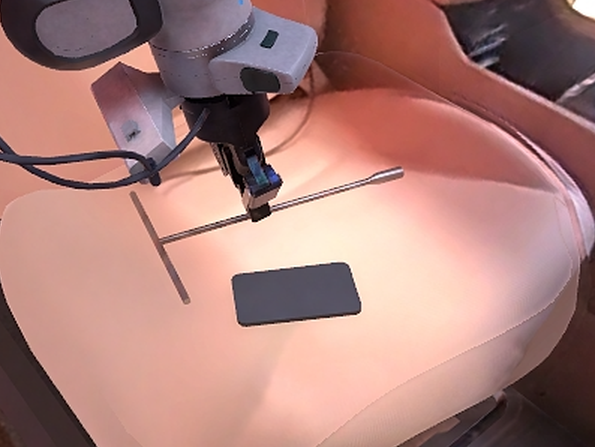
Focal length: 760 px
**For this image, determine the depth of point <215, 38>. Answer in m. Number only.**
0.568

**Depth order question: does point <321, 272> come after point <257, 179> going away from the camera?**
yes

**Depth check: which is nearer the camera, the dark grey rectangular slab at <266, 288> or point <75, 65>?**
point <75, 65>

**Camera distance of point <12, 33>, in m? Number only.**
0.529

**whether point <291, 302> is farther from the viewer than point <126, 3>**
yes

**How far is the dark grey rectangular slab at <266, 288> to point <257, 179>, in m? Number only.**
0.138

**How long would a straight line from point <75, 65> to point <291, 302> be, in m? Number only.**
0.313

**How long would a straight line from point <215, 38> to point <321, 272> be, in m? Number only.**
0.287

